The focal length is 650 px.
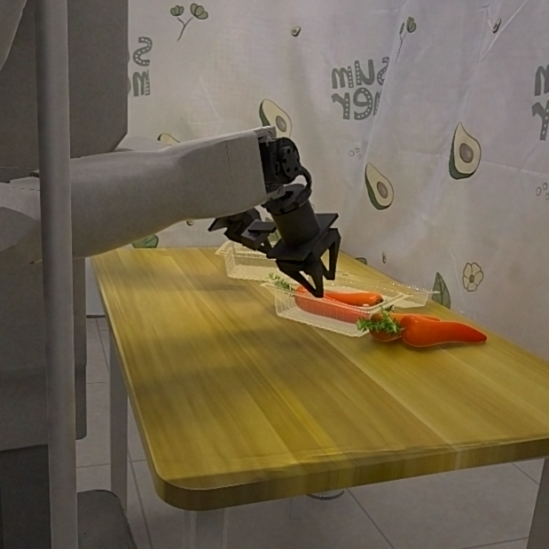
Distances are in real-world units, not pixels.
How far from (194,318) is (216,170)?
13.51 inches

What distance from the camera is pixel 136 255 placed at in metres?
1.419

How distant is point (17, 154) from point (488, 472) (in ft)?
5.811

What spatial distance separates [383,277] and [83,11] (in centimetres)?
80.5

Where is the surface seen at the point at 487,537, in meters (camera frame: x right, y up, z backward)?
(0.568, -0.705, -1.732)

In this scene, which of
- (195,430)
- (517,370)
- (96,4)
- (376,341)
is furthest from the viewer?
(376,341)

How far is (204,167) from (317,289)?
0.944 ft

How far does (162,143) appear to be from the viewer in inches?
48.01

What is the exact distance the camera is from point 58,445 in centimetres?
47.1

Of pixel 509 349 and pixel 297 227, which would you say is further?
pixel 509 349

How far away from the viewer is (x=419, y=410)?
76.6cm

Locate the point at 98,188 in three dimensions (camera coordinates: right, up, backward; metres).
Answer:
(-0.179, 0.087, -0.654)

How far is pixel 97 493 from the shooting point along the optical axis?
1.366 meters

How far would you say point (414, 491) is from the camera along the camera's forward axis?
1.920 m

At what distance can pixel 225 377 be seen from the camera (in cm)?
81.7

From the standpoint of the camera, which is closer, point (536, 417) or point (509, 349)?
point (536, 417)

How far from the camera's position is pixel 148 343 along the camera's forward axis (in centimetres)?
91.2

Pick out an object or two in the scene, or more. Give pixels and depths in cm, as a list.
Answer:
- red-orange carrot (427,336): 95.7 cm
